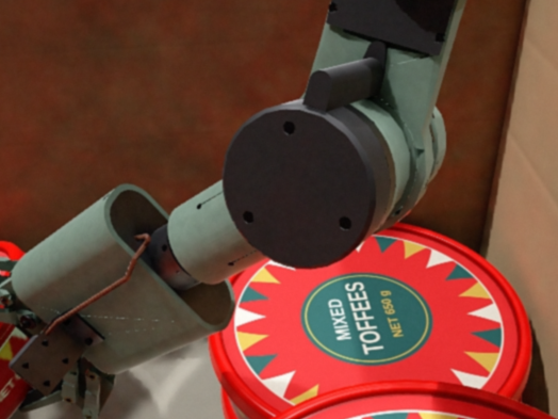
Measure how far pixel column 99, row 213 and pixel column 541, row 317 are from each other.
1: 32.7 centimeters
2: 16.9 centimeters
1
How far off is pixel column 149, row 299 from pixel column 416, row 316?
1: 15.6 centimeters
2: 22.8 centimeters
2
Distance of pixel column 80, row 377 from the lens?
1: 45.1 centimeters
2: 83.3 centimeters
1
For this image, determine the depth of pixel column 330, row 370.
1: 46.3 centimeters
2: 101.7 centimeters
1
From where this photo was taken, how far away is pixel column 149, row 299?
1: 36.0 centimeters
2: 17.4 centimeters
1
What's the distance between pixel column 440, row 255 and pixel column 80, row 377?
1: 49.0 centimeters
2: 79.4 centimeters
3: 30.2 centimeters
3
Which is further off, pixel column 541, row 317 or pixel column 99, row 213?
1: pixel column 99, row 213
2: pixel column 541, row 317
2
Pixel column 440, row 255 closer than 100 centimeters to the lens?
1: No
2: Yes
2
